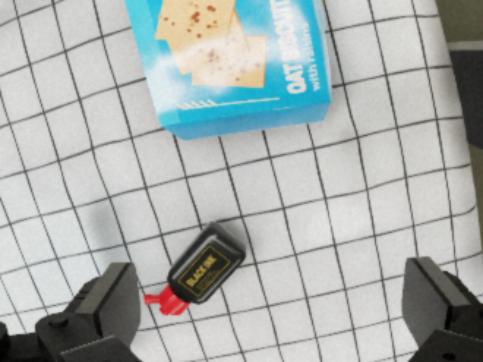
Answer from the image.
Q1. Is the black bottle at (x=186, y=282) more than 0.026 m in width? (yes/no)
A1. yes

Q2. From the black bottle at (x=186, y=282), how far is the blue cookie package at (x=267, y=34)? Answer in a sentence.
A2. Taking depth into account, the black bottle at (x=186, y=282) and the blue cookie package at (x=267, y=34) are 0.221 m apart.

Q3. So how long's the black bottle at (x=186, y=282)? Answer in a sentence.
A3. Measured along its longest side, the black bottle at (x=186, y=282) is about 0.076 m.

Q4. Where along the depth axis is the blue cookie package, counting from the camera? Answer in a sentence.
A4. From where the picture was taken, the blue cookie package is about 0.344 m away.

